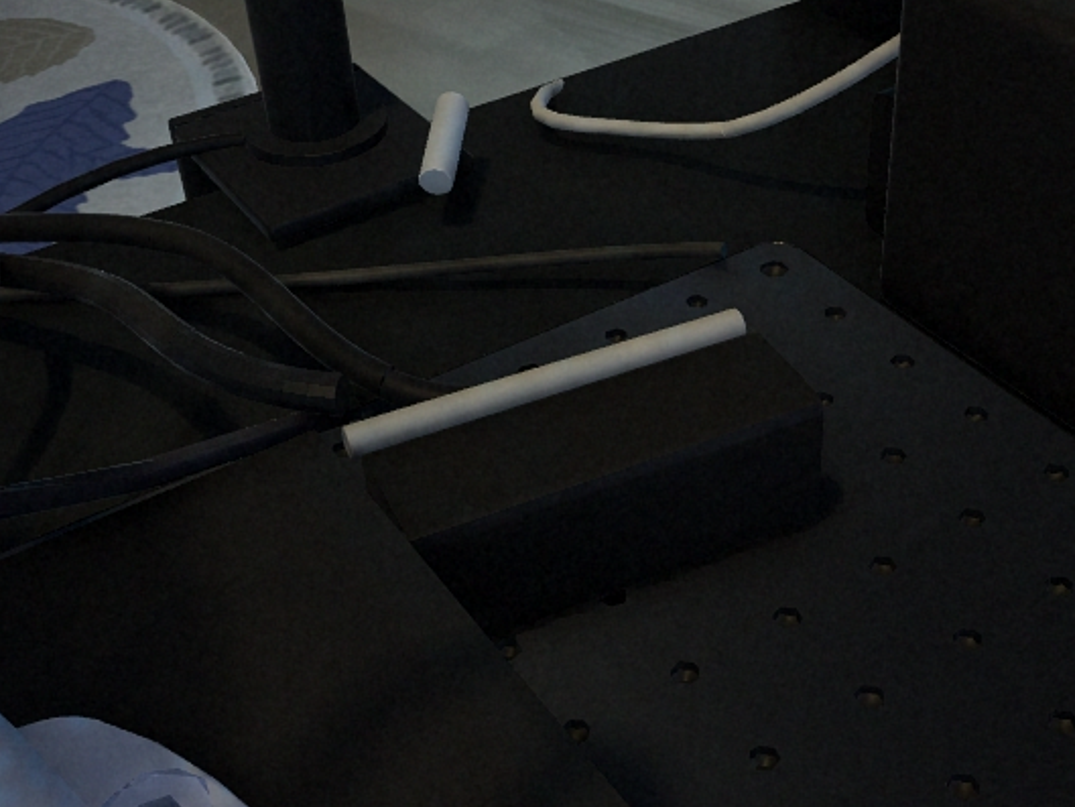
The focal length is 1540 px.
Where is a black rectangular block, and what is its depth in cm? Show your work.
Location: (608, 446)
Edge pixels: (563, 360), (632, 585)
Apparent size = sqrt((632 - 563)**2 + (585 - 360)**2) = 235 px
True size ~ 4.8 cm
Distance = focal length * true size / apparent size = 1540 * 4.8 / 235 = 31.5 cm
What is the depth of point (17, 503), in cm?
27.0
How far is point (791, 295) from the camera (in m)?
0.40
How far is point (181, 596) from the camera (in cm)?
27.2
